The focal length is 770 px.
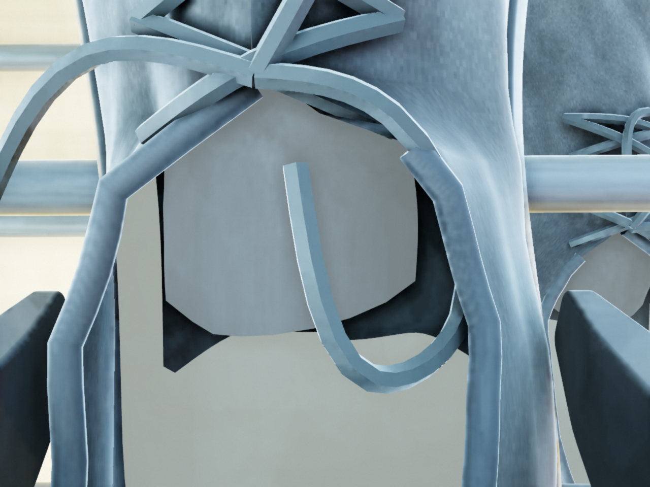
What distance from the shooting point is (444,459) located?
0.134 m

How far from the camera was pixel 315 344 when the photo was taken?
136mm

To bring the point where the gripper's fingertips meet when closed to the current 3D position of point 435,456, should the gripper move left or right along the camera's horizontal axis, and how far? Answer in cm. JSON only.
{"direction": "right", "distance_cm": 2.1}

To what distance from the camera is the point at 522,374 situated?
0.356 ft

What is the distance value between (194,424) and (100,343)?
30mm

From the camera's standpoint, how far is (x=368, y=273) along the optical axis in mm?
120

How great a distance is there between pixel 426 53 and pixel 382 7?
0.57 inches

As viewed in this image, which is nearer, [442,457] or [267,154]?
[267,154]

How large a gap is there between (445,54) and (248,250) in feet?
0.137

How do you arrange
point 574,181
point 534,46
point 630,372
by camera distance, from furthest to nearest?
1. point 534,46
2. point 574,181
3. point 630,372

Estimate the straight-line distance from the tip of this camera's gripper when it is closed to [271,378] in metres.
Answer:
0.022

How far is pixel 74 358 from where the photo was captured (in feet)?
0.328

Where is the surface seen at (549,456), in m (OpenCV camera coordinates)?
(0.033, 0.031, 0.113)

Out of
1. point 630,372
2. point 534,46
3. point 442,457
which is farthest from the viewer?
point 534,46

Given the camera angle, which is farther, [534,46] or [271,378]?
[534,46]

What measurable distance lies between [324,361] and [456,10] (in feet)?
0.205

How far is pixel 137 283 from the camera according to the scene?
0.454ft

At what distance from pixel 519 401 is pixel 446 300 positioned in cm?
3.2

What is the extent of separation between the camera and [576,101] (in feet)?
0.953

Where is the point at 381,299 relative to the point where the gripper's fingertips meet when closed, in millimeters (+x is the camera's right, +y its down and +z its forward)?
(11, -3, 2)

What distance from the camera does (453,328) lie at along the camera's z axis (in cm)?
10.5

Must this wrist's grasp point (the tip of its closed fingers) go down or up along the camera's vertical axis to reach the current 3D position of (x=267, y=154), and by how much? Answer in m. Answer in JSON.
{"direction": "up", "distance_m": 0.024}

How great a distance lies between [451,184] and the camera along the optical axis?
9.9 centimetres

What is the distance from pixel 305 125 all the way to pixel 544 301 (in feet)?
0.631

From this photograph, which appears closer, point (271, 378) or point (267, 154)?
point (267, 154)

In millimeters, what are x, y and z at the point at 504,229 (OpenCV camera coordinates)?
(27, -2, 115)

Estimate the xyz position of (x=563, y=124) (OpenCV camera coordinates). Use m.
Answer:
(0.090, -0.045, 0.292)
